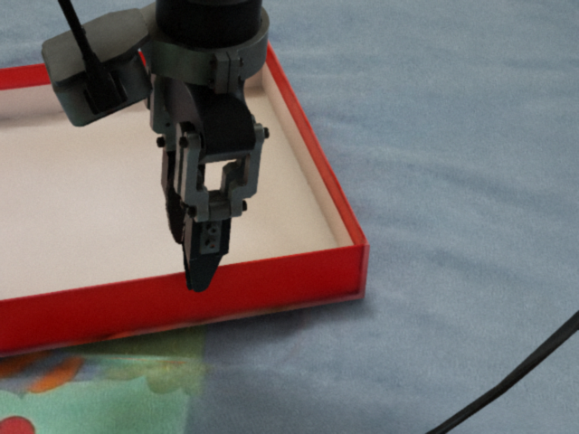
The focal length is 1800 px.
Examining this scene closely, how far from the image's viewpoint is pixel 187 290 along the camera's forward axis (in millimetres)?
945

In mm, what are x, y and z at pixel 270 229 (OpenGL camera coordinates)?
(-11, -7, -1024)

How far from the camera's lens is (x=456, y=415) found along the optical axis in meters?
0.551

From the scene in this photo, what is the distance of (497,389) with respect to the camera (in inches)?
22.15

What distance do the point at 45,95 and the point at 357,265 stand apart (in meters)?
0.241

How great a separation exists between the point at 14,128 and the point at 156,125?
208 mm

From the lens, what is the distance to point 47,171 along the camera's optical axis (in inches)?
41.52

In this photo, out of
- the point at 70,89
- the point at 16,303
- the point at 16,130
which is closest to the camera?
the point at 70,89

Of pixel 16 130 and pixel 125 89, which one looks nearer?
pixel 125 89

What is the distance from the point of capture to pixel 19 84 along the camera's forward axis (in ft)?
3.535

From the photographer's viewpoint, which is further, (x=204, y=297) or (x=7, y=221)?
(x=7, y=221)

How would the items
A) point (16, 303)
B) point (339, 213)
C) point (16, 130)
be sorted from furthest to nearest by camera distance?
point (16, 130) > point (339, 213) > point (16, 303)

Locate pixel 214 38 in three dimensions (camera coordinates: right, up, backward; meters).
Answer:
(-0.034, 0.081, -0.820)

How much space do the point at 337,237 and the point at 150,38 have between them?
22.8cm

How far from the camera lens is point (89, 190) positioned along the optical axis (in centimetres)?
104.3

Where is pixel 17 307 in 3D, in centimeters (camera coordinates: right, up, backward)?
(-13.8, -4.6, -91.8)

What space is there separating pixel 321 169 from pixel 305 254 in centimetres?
8.6

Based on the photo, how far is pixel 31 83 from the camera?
1.079 meters

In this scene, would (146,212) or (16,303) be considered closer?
(16,303)

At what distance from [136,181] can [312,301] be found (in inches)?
5.63

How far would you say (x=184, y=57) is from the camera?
825mm

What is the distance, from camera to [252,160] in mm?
852

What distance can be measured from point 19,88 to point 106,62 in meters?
0.271
